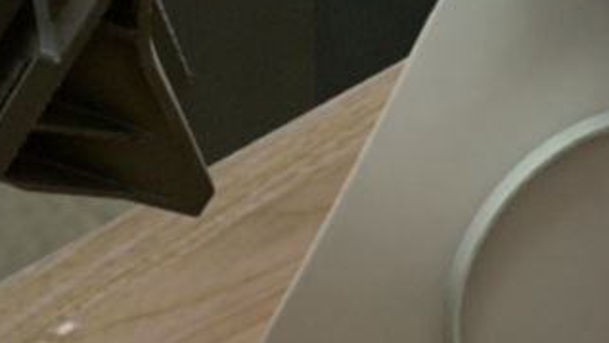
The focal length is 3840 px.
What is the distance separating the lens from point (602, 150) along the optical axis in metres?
1.266

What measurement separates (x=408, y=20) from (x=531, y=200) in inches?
28.10

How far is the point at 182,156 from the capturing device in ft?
3.925

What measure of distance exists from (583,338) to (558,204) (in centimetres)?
5.9

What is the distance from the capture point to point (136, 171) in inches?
47.10

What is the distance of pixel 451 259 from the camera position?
1258 millimetres

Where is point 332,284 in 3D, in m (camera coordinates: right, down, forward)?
(0.009, 0.037, 1.250)

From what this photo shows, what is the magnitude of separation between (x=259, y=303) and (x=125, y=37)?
319 millimetres

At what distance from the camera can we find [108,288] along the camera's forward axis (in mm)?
1471

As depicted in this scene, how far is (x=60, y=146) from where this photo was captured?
1184 mm

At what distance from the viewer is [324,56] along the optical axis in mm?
1942

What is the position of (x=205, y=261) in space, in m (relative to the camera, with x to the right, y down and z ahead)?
(-0.038, 0.035, 1.479)

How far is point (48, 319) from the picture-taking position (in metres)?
1.462
